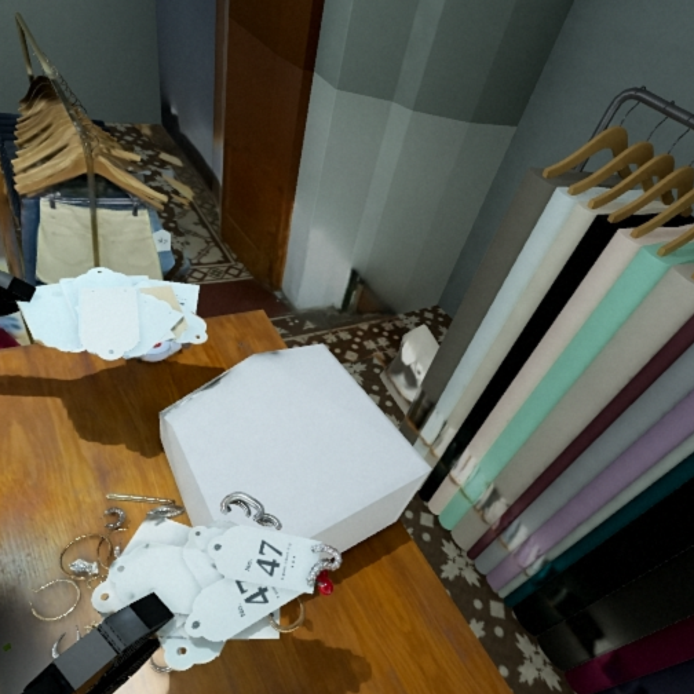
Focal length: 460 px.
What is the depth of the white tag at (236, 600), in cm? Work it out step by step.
Physical size: about 4.5 cm
Opposite edges: (223, 578), (251, 624)
Apparent size = sqrt((251 - 223)^2 + (624 - 578)^2) = 54 px
Distance from the camera = focal length * physical size / apparent size = 460 * 4.5 / 54 = 38.3 cm
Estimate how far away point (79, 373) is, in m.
0.76
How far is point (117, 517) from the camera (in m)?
0.63
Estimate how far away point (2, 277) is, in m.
0.55
